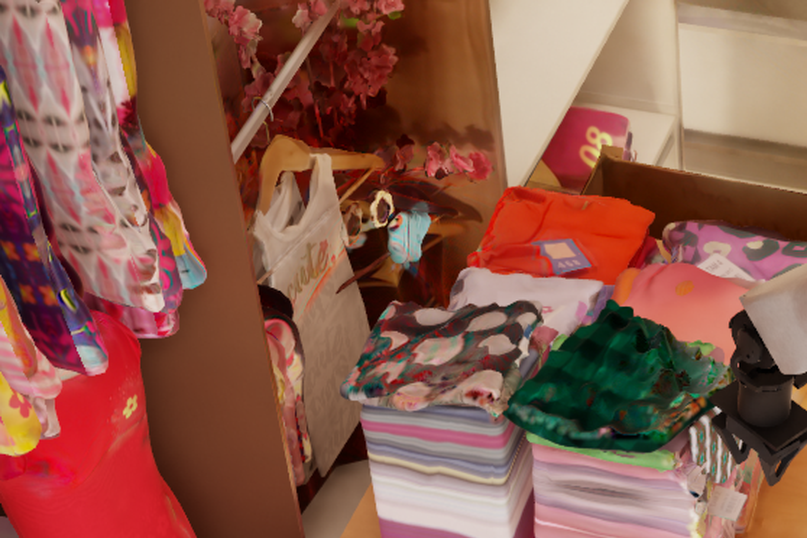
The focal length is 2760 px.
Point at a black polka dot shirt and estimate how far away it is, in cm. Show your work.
Position in the image: (459, 346)
Edges: (361, 353), (543, 319)
Apparent span = sqrt((543 - 361)^2 + (353 - 319)^2) = 185 px
Physical span ≈ 21.6 cm
Depth = focal length * physical span / apparent span = 2760 * 21.6 / 185 = 322.2 cm
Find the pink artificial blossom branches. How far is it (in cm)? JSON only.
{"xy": [372, 84], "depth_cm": 408.7}
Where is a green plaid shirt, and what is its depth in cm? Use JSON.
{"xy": [606, 388], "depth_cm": 308.5}
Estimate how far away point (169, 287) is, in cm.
325.0
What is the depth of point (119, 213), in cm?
314.9
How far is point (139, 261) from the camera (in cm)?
319.7
